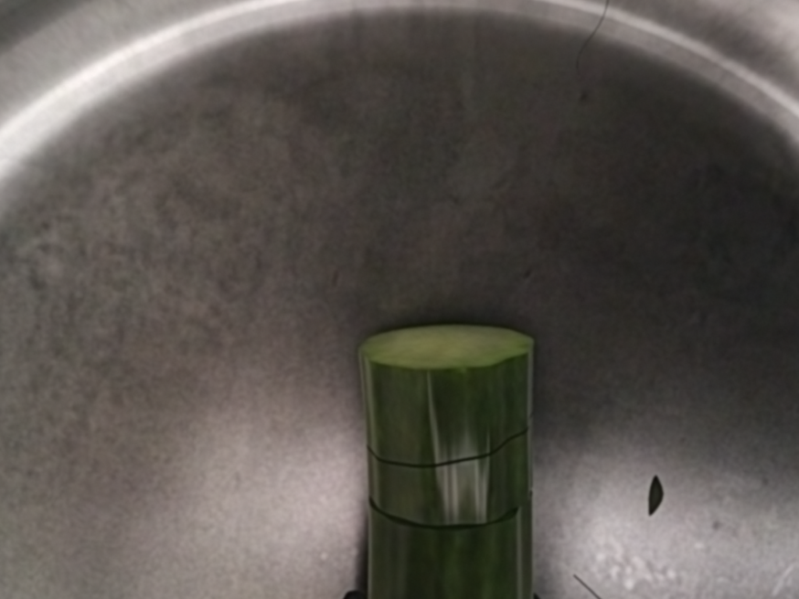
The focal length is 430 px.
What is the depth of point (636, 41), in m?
0.079
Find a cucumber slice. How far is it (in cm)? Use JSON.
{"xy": [417, 390], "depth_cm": 5.6}
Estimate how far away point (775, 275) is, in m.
0.084
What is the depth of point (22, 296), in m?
0.081
